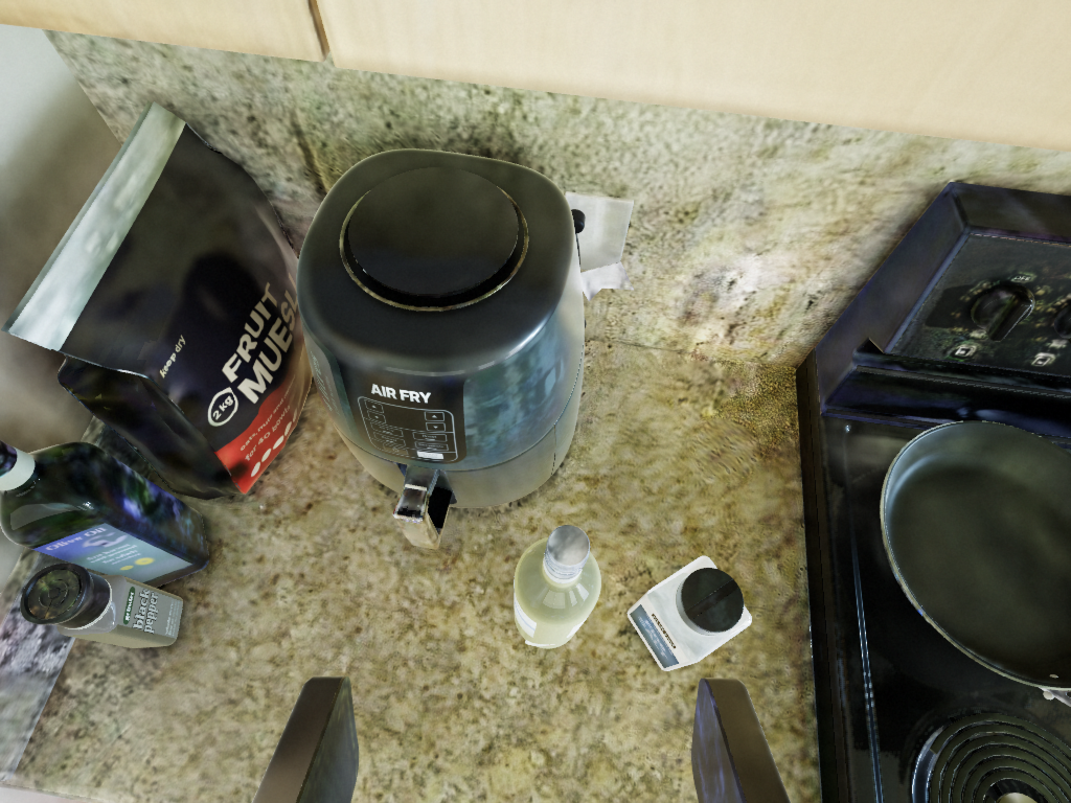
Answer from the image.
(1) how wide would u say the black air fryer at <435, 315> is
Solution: 9.8 inches
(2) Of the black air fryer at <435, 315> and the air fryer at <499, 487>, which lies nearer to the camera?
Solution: The black air fryer
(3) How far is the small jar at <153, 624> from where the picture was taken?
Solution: 24.4 inches
